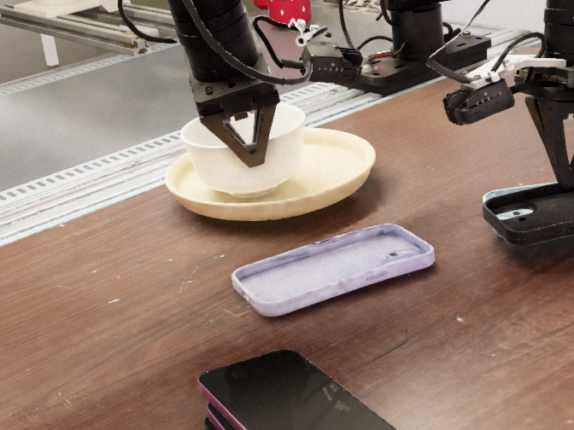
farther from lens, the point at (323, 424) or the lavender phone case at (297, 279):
the lavender phone case at (297, 279)
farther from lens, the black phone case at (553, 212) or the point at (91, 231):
the point at (91, 231)
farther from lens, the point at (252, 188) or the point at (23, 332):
the point at (252, 188)
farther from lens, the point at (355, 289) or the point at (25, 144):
the point at (25, 144)
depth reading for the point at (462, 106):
842mm
